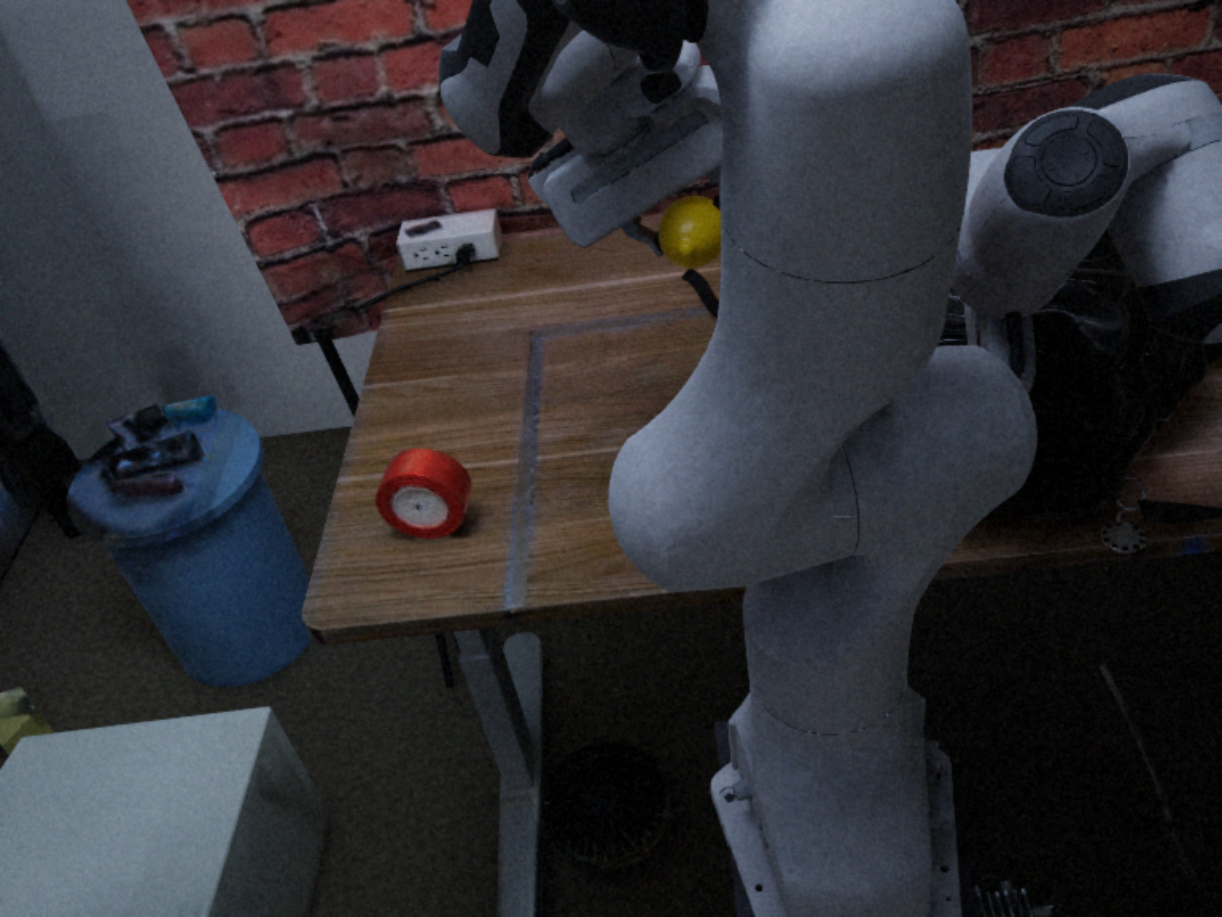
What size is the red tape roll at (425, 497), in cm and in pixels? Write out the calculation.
True size ~ 9.0 cm
Edges: (382, 479), (467, 507)
Size in the image = sqrt((467 - 382)**2 + (507 - 479)**2) = 89 px
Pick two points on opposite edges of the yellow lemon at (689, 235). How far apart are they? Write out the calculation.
True size ~ 6.5 cm
Edges: (689, 196), (689, 269)
Size in the image = 269 - 196 = 73 px
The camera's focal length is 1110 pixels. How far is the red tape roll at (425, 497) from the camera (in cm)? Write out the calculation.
Distance from the camera = focal length * true size / size in the image = 1110 * 9.0 / 89 = 112.2 cm
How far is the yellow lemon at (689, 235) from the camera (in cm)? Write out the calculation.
Distance from the camera = focal length * true size / size in the image = 1110 * 6.5 / 73 = 98.8 cm
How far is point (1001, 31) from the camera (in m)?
1.464
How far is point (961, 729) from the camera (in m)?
1.897
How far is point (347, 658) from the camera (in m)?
2.214
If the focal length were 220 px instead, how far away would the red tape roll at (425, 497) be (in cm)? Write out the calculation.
Distance from the camera = focal length * true size / size in the image = 220 * 9.0 / 89 = 22.2 cm
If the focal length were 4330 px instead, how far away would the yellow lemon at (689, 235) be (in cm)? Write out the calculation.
Distance from the camera = focal length * true size / size in the image = 4330 * 6.5 / 73 = 385.5 cm
